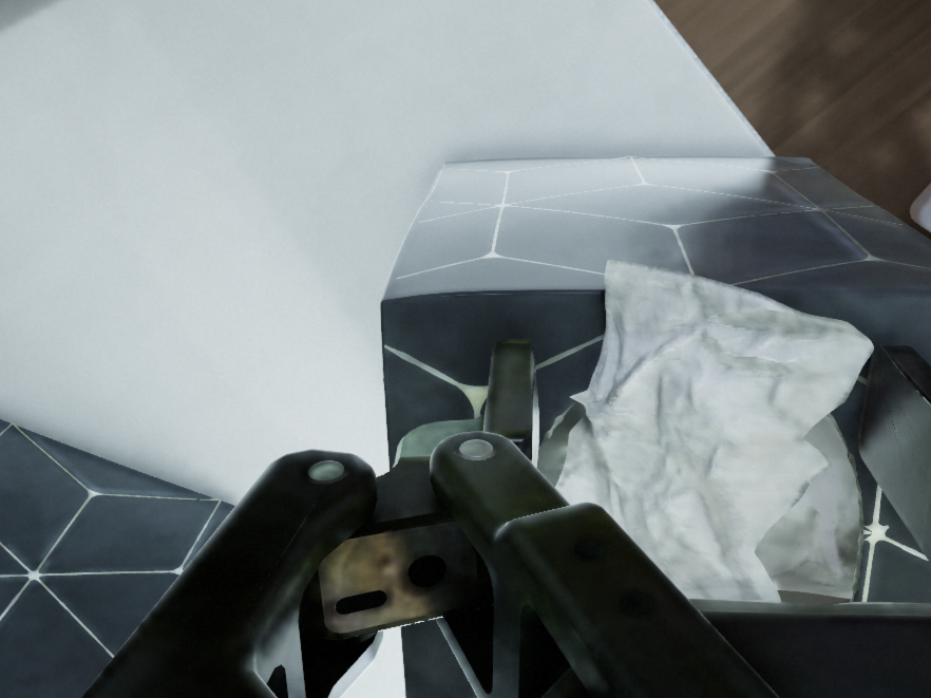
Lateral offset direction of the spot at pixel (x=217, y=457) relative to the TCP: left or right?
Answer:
Left, that's it.
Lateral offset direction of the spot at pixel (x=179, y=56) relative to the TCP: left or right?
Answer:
Left, that's it.
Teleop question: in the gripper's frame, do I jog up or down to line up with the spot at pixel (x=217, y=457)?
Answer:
The gripper should go down.
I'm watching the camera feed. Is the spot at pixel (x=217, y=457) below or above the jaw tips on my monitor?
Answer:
In the image, the spot at pixel (x=217, y=457) is below the jaw tips.
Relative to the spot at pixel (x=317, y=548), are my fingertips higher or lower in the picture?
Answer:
In the picture, the fingertips appear higher than the spot at pixel (x=317, y=548).
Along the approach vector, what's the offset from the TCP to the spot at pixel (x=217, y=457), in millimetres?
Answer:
That'd be 127 mm.
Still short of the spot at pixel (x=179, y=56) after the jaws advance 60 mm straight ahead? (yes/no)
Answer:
Yes.
